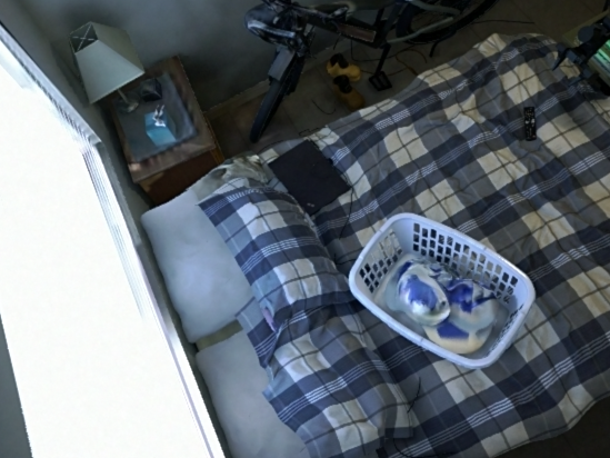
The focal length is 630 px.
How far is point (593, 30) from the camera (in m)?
2.220
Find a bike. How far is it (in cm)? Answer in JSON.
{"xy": [275, 19], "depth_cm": 279.6}
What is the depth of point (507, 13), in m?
3.796
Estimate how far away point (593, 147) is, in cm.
252.9
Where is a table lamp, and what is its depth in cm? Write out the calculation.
Position in the image: (111, 51)
Opposite edges: (80, 78), (138, 56)
Size in pixels = √((138 − 80)² + (78 − 56)²) = 62 px
Actual size ≈ 28.9 cm
Distance from the camera = focal length × actual size ÷ size in pixels = 630 × 28.9 ÷ 62 = 293.7 cm
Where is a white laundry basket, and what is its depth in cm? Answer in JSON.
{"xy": [405, 229], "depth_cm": 242.3}
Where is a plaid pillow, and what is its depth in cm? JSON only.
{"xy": [329, 417], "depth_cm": 210.9}
